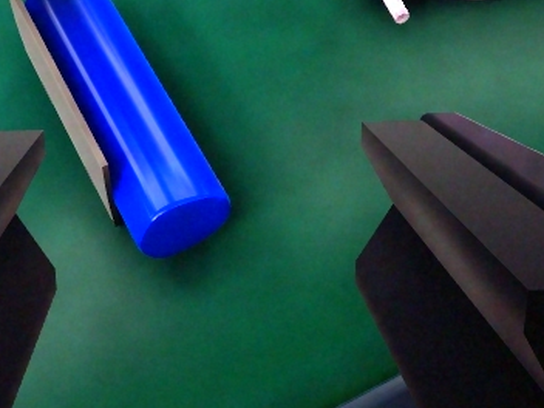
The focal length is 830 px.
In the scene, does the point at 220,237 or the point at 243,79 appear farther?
the point at 243,79

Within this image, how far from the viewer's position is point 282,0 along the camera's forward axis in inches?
8.01

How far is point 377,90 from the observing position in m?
0.191

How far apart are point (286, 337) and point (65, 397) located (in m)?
0.044

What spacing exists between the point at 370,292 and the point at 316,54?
10.4 cm

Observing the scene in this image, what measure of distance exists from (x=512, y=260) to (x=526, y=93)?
14.2 cm

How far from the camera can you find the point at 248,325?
162 millimetres

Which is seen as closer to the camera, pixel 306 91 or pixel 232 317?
pixel 232 317

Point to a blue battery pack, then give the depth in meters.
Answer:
[57,17], 0.171 meters

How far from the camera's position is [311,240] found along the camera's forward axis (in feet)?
0.563

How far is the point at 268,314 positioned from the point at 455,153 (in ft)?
0.264

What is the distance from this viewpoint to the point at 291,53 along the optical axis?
0.641 ft

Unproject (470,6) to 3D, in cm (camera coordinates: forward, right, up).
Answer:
(20.5, 4.7, 4.7)

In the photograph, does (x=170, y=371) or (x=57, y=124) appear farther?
(x=57, y=124)

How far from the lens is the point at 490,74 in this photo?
0.641 feet

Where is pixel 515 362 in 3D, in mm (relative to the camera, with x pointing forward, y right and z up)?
(69, 19, -13)

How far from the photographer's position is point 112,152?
0.157m

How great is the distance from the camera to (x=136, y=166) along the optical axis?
0.505ft
